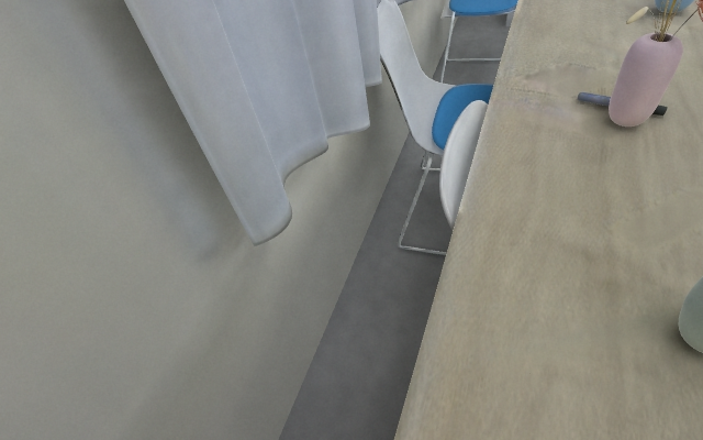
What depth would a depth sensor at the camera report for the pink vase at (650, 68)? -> 0.596 metres
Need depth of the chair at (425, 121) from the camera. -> 1.316 metres
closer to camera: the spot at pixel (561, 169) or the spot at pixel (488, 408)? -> The spot at pixel (488, 408)
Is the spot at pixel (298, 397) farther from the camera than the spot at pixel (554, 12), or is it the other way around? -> The spot at pixel (298, 397)
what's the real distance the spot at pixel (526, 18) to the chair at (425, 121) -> 0.409 metres
